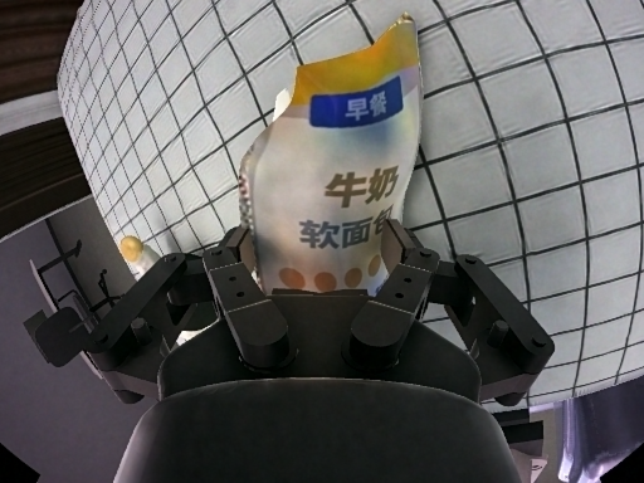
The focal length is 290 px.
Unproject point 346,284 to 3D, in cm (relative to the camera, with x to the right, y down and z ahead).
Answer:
(1.3, 2.3, 15.5)

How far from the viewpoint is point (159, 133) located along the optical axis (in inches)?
9.71

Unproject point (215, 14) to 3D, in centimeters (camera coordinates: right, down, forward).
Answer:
(-8.3, -17.6, 16.6)

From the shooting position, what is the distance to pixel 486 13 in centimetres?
10.4

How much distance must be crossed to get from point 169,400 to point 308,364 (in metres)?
0.037

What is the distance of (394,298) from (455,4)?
0.517ft

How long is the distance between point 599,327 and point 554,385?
7.0 cm

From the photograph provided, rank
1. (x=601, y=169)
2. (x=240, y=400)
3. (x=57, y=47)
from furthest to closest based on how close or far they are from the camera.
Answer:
(x=57, y=47)
(x=601, y=169)
(x=240, y=400)

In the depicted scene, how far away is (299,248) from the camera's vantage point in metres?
0.142

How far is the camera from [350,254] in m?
0.149

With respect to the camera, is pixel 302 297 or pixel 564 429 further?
pixel 564 429

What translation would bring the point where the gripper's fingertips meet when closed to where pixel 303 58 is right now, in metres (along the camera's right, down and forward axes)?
(-0.011, -0.114, 0.004)

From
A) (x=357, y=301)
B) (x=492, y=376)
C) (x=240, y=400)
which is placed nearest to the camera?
(x=240, y=400)

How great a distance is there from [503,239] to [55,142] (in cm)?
84.3

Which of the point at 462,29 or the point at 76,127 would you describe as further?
the point at 76,127

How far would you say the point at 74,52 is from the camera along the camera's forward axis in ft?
0.853

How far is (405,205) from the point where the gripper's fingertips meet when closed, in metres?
0.060

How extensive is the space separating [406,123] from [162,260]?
123mm

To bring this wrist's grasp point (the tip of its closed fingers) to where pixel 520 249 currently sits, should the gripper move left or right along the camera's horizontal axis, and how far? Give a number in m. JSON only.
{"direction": "right", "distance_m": 0.123}

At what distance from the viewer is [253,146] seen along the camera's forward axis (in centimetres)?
10.9

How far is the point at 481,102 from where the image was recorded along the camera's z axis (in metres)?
0.129

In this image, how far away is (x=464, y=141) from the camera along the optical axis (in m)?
0.142

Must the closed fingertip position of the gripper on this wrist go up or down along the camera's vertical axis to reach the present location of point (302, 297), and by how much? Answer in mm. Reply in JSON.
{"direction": "down", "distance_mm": 21}

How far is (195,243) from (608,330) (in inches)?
15.22

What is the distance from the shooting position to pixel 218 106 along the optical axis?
20.1cm

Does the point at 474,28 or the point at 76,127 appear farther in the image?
the point at 76,127

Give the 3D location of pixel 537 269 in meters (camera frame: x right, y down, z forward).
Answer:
(0.138, 0.018, 0.149)
